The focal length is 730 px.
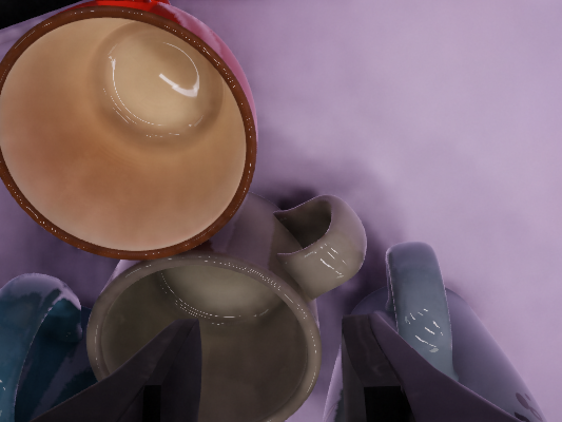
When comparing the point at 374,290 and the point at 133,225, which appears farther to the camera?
the point at 374,290

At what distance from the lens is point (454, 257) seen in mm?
250

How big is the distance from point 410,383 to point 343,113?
0.135 metres

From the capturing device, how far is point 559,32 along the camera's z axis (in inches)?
8.41

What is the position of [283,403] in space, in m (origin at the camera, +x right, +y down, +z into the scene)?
(0.001, 0.057, 0.215)

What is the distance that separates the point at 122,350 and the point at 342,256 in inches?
2.98

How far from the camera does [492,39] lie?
21.5cm

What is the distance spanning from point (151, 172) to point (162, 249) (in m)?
0.036

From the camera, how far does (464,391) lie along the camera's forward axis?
10.0 centimetres

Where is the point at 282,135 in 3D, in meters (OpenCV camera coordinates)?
(0.000, -0.024, 0.232)

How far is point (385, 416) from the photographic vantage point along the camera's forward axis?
105mm

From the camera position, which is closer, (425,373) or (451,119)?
(425,373)

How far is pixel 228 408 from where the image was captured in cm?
22.6

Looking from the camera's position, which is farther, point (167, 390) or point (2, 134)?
point (2, 134)

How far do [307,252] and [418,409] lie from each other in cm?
10.5

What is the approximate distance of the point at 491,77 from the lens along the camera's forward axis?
0.723ft

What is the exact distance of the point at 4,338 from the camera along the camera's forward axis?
0.555ft

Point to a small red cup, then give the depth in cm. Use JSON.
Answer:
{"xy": [166, 126], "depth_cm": 22.5}
